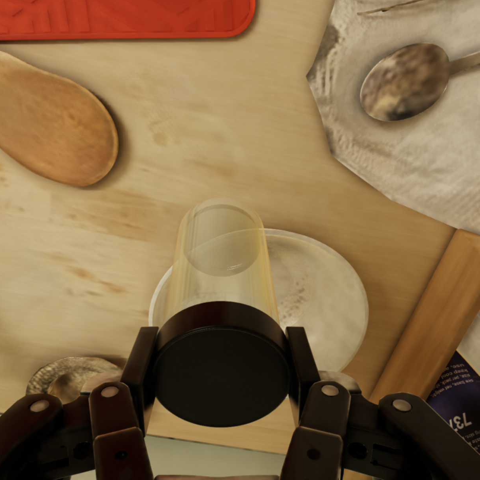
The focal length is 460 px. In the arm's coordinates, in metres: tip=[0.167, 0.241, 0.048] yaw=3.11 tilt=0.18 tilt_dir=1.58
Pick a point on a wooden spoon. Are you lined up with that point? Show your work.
Wooden spoon: pixel (80, 151)
Spot straight below the gripper: (222, 243)
Error right in the picture ≈ -0.091 m
Error up in the picture ≈ 0.032 m
Picture right, in the arm's axes = (cos(yaw), sin(yaw)) = (cos(3.11), sin(3.11)) = (-1.000, 0.032)
Picture up, in the arm's axes = (-sin(yaw), cos(yaw)) = (-0.032, -1.000)
Move = error right * picture right + error up * picture up = -0.091 * (-1.000, 0.032) + 0.032 * (-0.032, -1.000) = (0.090, -0.035) m
Target = tip + move = (0.167, 0.241) + (0.090, -0.035) = (0.257, 0.206) m
Length of the move = sqrt(0.090^2 + (-0.035)^2) = 0.097 m
Lined up (within 0.02 m)? 0.097 >= 0.02, so no
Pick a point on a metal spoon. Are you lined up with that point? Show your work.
Metal spoon: pixel (415, 80)
Spot straight below the gripper: (222, 243)
Error right in the picture ≈ 0.117 m
Error up in the picture ≈ 0.076 m
Picture right, in the arm's axes = (cos(yaw), sin(yaw)) = (cos(3.11), sin(3.11)) = (-1.000, 0.032)
Picture up, in the arm's axes = (-sin(yaw), cos(yaw)) = (-0.032, -1.000)
Move = error right * picture right + error up * picture up = 0.117 * (-1.000, 0.032) + 0.076 * (-0.032, -1.000) = (-0.119, -0.072) m
Target = tip + move = (0.167, 0.241) + (-0.119, -0.072) = (0.048, 0.169) m
Length of the move = sqrt((-0.119)^2 + (-0.072)^2) = 0.139 m
Lined up (within 0.02 m)? 0.139 >= 0.02, so no
